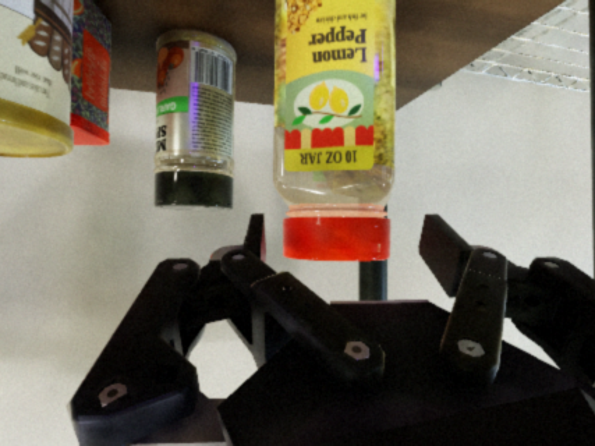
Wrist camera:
For pixel (350,240) versus pixel (553,226), the deeper object is pixel (553,226).
From the lens, pixel (177,73) is about 22.7 cm away.
Along the camera's viewing axis, pixel (162,264) is 11.2 cm out.
The spice bottle at (195,135) and the seasoning bottle at (347,52) are 11.7 cm apart.
